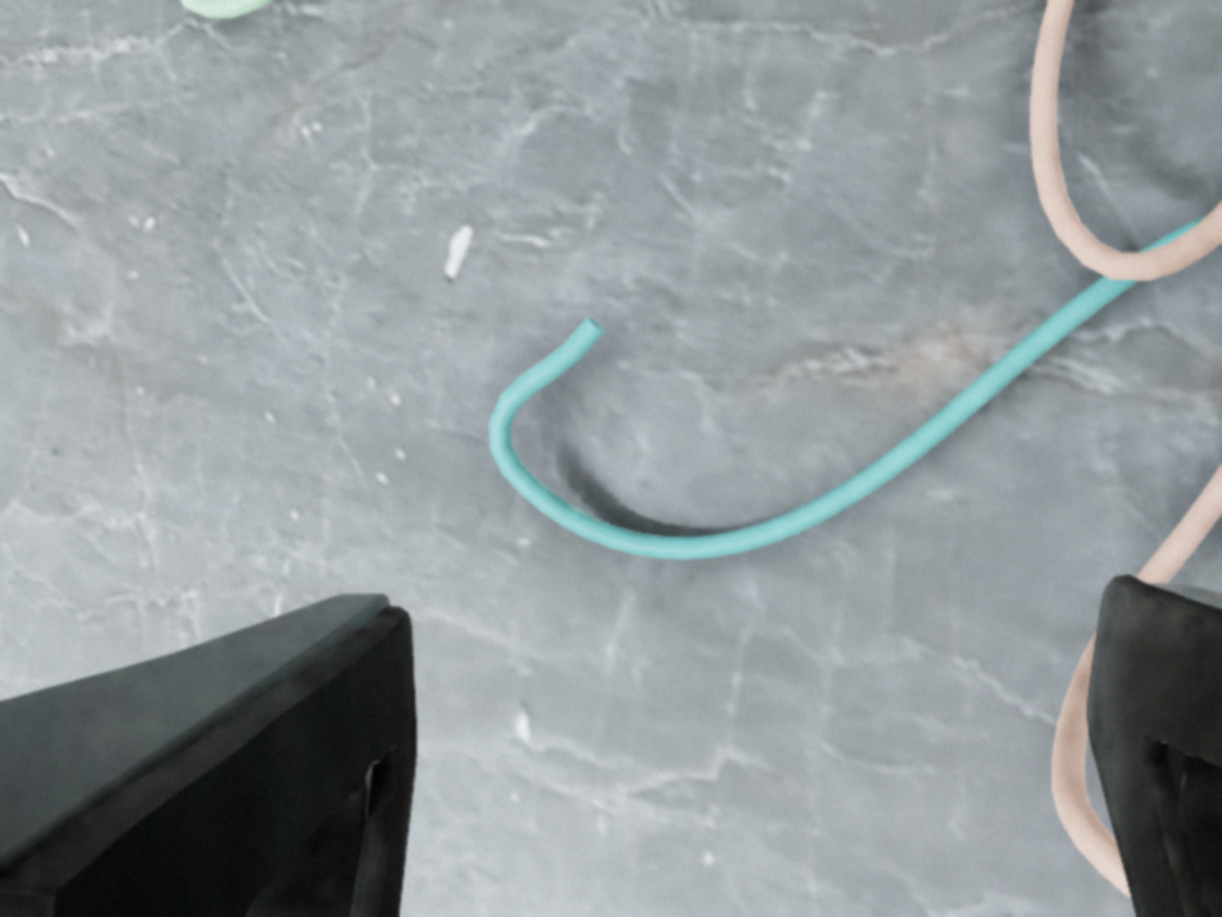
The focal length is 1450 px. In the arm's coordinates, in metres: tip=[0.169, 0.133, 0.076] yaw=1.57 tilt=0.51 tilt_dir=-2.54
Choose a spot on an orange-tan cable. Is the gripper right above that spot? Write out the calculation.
Orange-tan cable: at (1200, 245)
Where the gripper would land: (914, 570)
Error right in the picture ≈ 0.039 m
Error up in the picture ≈ 0.043 m
Picture right, in the arm's axes = (cos(yaw), sin(yaw)) = (cos(1.57), sin(1.57)) = (0.001, 1.000)
Picture up, in the arm's axes = (-sin(yaw), cos(yaw)) = (-1.000, 0.001)
Move = error right × picture right + error up × picture up = 0.039 × (0.001, 1.000) + 0.043 × (-1.000, 0.001) = (-0.043, 0.039) m
New position = tip + move = (0.169, 0.133) + (-0.043, 0.039) = (0.126, 0.172) m
Length of the move = √((-0.043)² + 0.039²) = 0.058 m
Lined up (within 0.02 m)? 0.058 ≥ 0.02, so no
